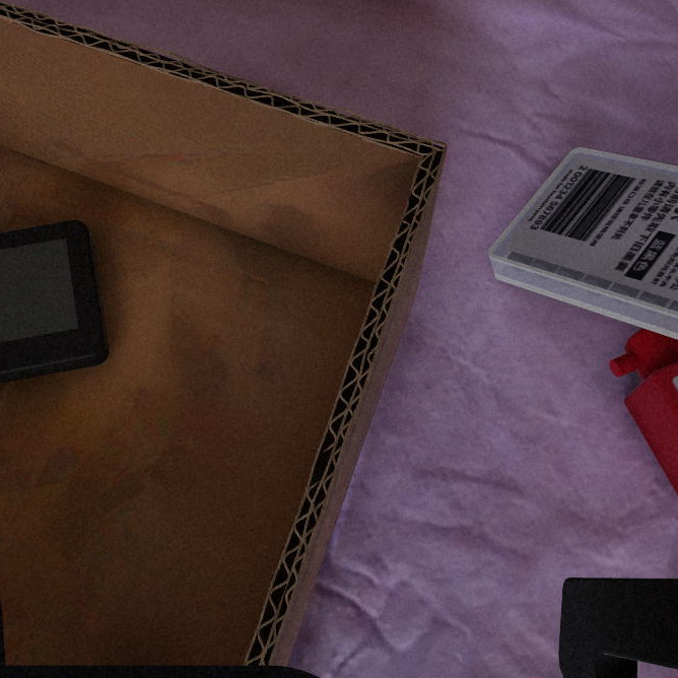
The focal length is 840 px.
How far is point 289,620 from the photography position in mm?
174

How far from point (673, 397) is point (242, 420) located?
0.119 meters

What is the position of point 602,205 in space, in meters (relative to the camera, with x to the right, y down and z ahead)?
(0.079, -0.040, 0.263)

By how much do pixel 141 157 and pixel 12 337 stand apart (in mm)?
64

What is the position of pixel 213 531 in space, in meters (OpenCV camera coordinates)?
(-0.035, 0.054, 0.228)

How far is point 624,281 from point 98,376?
153 millimetres

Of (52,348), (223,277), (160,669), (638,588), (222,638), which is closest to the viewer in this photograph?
(160,669)

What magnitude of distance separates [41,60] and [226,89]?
0.055m

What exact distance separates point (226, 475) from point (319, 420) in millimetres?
31

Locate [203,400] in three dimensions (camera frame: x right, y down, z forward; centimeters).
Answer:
(-4.0, 1.8, 24.3)

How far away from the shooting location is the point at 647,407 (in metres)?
0.247

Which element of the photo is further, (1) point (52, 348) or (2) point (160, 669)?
(1) point (52, 348)

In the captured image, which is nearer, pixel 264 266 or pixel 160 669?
pixel 160 669

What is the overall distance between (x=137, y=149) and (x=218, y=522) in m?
0.109

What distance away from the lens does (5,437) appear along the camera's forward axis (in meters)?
0.235

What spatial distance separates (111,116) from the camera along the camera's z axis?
0.233 m

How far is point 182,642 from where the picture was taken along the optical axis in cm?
21.7

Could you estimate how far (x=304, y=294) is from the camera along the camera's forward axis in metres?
0.257

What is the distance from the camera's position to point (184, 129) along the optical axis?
22.5cm

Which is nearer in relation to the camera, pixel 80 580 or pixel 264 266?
pixel 80 580

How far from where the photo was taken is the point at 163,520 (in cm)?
22.9

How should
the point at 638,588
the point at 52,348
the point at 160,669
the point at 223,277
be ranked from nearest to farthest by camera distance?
the point at 160,669
the point at 638,588
the point at 52,348
the point at 223,277

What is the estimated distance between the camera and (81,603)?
0.219 metres
